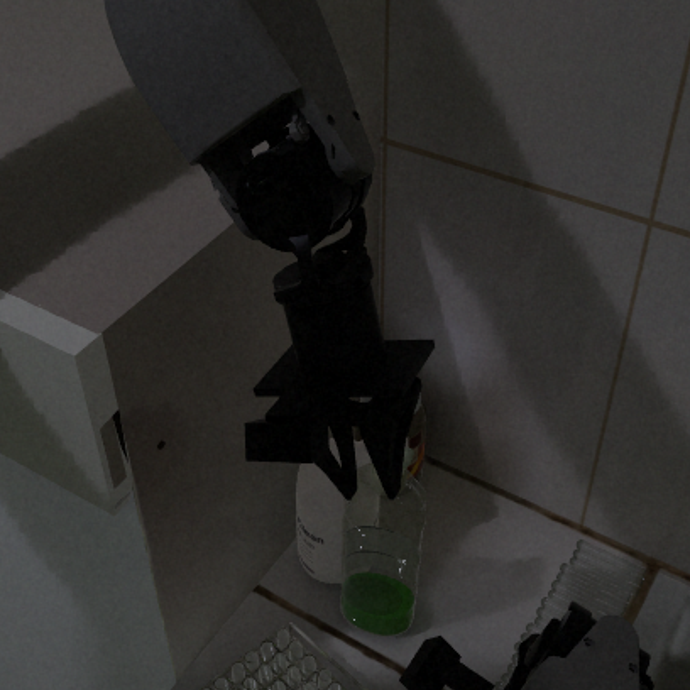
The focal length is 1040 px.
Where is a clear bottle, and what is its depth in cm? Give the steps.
Location: (374, 607)
Endpoints: (341, 547), (420, 553)
Apparent span = sqrt((420 - 341)^2 + (553 - 547)^2) = 79 px
True span: about 7.3 cm
Distance = focal length * true span / apparent span = 1040 * 7.3 / 79 = 96.1 cm
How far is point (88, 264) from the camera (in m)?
0.74
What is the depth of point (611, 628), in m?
0.66
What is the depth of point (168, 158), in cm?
84.4
